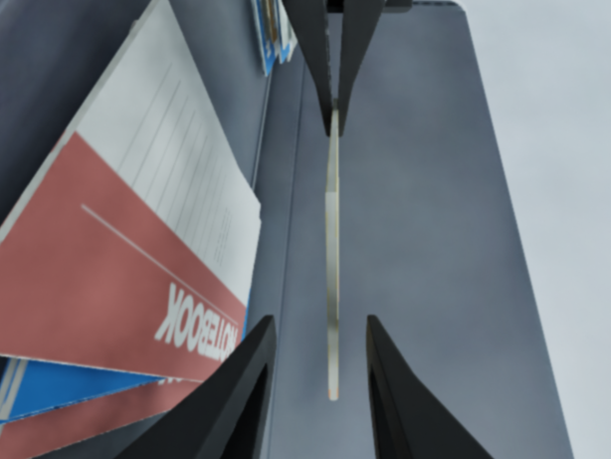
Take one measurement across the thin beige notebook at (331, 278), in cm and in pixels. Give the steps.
Physical size: about 12.9 cm
Edges: (331, 116), (331, 400)
Size in pixels = 400 - 116 = 284 px
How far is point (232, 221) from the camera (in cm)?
27.2
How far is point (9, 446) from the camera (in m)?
0.100
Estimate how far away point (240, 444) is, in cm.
8.6
